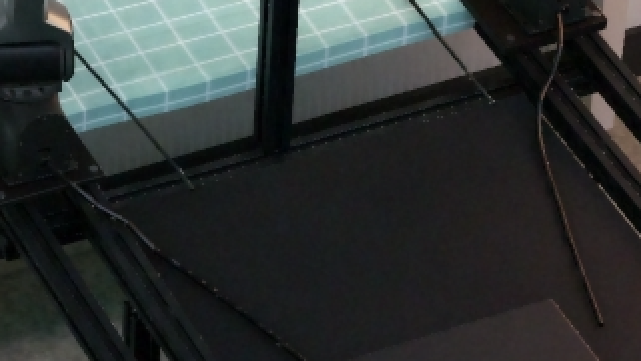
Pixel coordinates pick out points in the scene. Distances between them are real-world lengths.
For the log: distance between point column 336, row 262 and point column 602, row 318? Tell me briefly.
About 28 cm apart.
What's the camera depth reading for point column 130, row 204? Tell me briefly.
Roughly 457 cm from the viewpoint.
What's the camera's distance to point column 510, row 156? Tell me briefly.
Estimated at 465 cm.
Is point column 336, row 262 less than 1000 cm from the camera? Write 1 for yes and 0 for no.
1
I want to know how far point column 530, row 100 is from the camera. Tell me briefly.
475 cm from the camera.
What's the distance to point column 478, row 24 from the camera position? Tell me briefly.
480 cm or so.
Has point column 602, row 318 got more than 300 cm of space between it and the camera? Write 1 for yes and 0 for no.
1
